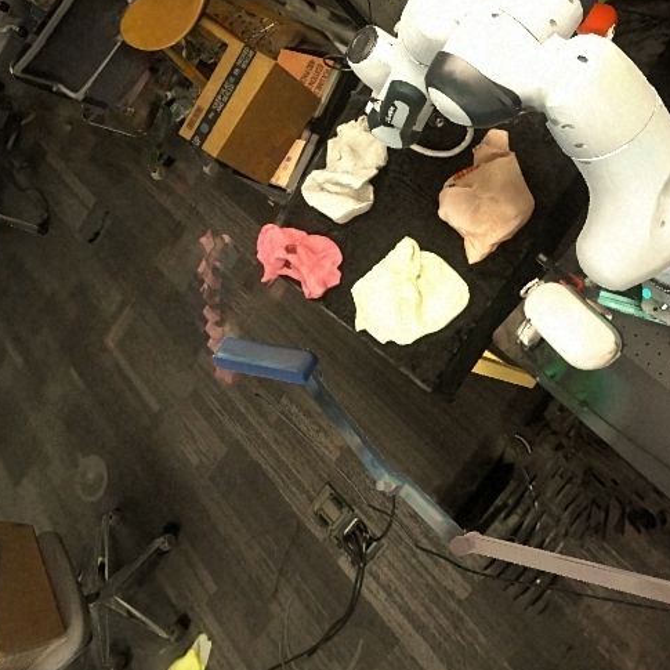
Input: What depth does the camera see the white cloth near (341, 187) at? Roughly is fine. Reply in plain English.
Output: The photo places the white cloth near (341, 187) at a depth of 1.5 m.
Input: If you measured straight from the mesh chair near (108, 65) to the white cloth near (341, 187) with a ruler, what would you get? Roughly is fine. Reply in plain English.
Output: The direct distance between the mesh chair near (108, 65) and the white cloth near (341, 187) works out to 1.9 m.
Input: Which is at a greater distance from the camera, the peach cloth near (502, 210) or the mesh chair near (108, 65)? Reply in plain English.
Output: Measured from the camera, the farther of the peach cloth near (502, 210) and the mesh chair near (108, 65) is the mesh chair.
Input: What's the depth of the cardboard box near (260, 109) in this frame? Roughly is fine. Reply in plain English.
Output: The camera depth at the cardboard box near (260, 109) is 1.9 m.
Input: Kindly provide the distance between the cardboard box near (260, 109) and the peach cloth near (502, 210). Roughly is fine. Reply in plain English.
Output: The 3D distance between the cardboard box near (260, 109) and the peach cloth near (502, 210) comes to 0.9 m.
Input: Give me the depth of the pale green cloth near (399, 304). Roughly is fine. Reply in plain English.
Output: The range from the camera to the pale green cloth near (399, 304) is 1.4 m.
Input: Which one's further back, the spot at (368, 587) or the spot at (383, 176)? Reply in plain English.
Output: Of the spot at (368, 587) and the spot at (383, 176), the one sitting further away is the spot at (368, 587).
